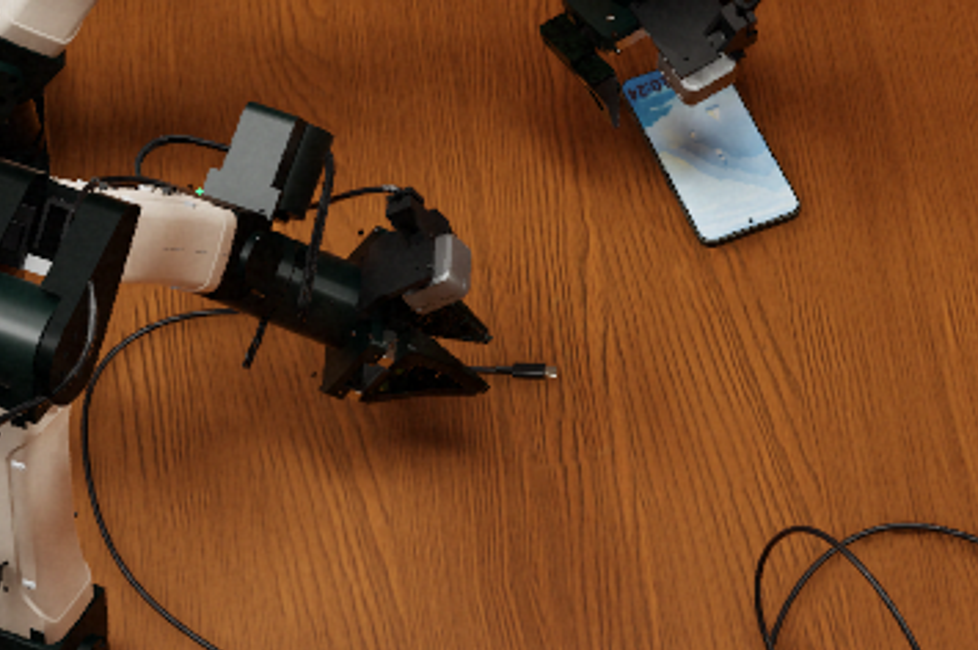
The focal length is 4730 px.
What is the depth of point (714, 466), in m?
3.132
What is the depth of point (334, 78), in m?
3.334
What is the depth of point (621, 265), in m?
3.229
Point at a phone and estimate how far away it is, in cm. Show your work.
Pixel: (739, 163)
Endpoints: (661, 175), (757, 124)
Size in pixels = √((757 − 661)² + (175 − 124)²) = 109 px
Actual size ≈ 7.9 cm
Distance from the camera = focal length × actual size / size in pixels = 4730 × 7.9 / 109 = 342.8 cm
